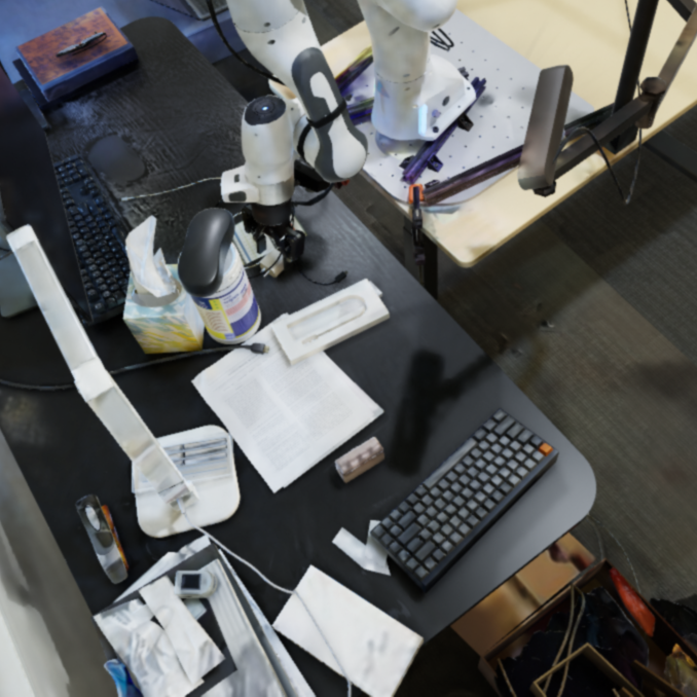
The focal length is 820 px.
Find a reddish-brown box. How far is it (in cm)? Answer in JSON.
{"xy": [40, 59], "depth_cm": 197.1}
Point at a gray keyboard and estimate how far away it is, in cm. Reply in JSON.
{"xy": [453, 527], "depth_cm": 127.4}
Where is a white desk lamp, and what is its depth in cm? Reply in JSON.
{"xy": [223, 496], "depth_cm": 137.8}
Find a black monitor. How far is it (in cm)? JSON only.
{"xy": [27, 164], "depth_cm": 150.3}
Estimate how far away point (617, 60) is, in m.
1.787
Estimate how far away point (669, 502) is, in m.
2.017
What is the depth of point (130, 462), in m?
1.439
